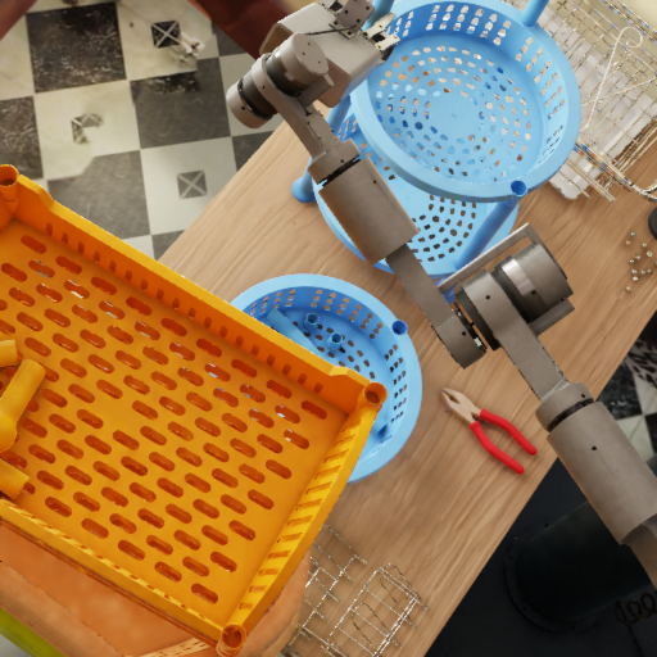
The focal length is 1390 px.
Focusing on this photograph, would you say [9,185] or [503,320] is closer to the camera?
[503,320]

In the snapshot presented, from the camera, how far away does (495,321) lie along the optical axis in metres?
1.253

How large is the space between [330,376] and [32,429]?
0.325 meters

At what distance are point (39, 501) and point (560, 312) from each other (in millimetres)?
536

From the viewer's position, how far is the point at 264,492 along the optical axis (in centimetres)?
139.5

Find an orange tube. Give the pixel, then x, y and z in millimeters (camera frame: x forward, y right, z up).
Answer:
[32, 372], at (1368, -291, -44)

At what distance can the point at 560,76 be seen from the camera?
173.7 centimetres

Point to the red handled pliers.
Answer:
[460,409]

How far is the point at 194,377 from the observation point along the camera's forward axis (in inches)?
57.21

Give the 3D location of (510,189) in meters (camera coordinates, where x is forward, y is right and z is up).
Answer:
(1.657, 0.216, 0.166)

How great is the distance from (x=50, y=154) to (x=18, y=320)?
132.7cm

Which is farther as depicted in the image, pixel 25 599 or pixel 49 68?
pixel 49 68

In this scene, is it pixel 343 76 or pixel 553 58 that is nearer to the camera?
pixel 343 76

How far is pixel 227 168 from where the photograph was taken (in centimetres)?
278.0

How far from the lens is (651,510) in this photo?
1.172 m

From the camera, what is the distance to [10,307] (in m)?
1.408

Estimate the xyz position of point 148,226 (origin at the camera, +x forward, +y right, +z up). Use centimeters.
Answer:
(269.7, -35.0, 19.8)

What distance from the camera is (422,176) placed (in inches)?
64.48

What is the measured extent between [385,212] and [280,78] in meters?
0.153

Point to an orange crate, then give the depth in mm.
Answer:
[284, 498], 1396 mm

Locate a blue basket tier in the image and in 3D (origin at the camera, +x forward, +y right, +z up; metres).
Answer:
(394, 330), at (1.881, 0.089, -0.003)
